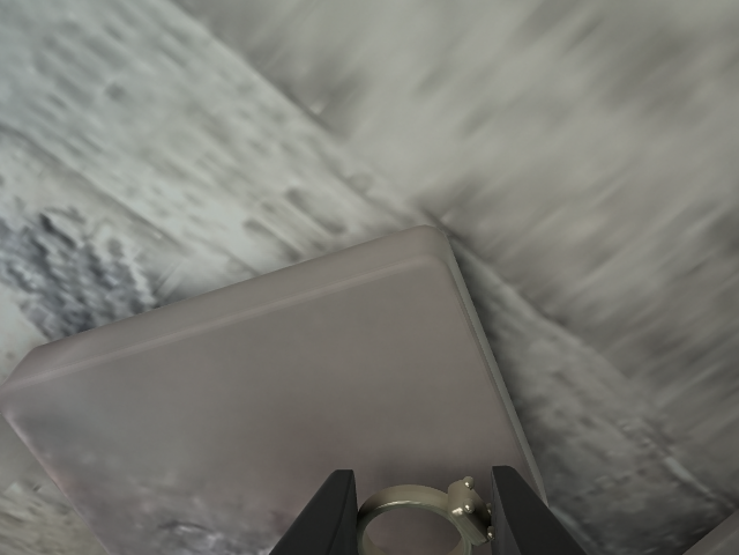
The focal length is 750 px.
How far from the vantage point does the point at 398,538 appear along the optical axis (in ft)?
0.433

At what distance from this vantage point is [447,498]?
0.351ft

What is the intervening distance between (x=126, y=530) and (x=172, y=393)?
33 millimetres

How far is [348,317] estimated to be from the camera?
112 mm

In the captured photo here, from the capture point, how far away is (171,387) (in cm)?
12.0

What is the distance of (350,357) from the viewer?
0.378 feet

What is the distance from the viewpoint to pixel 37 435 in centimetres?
12.5

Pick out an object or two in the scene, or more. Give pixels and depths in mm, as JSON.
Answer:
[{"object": "ring", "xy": [464, 519], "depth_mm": 104}]

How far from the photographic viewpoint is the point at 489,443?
0.121 metres

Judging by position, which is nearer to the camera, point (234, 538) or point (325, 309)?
point (325, 309)

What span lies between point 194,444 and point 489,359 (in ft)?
0.166

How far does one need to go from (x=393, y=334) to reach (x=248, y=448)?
0.033 meters

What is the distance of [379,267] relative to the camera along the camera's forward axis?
10.9 centimetres

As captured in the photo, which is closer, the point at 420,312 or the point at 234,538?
the point at 420,312

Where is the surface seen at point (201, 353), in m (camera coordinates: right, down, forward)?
(-0.026, 0.012, 0.116)

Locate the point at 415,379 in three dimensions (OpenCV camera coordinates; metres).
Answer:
(0.007, 0.016, 0.116)
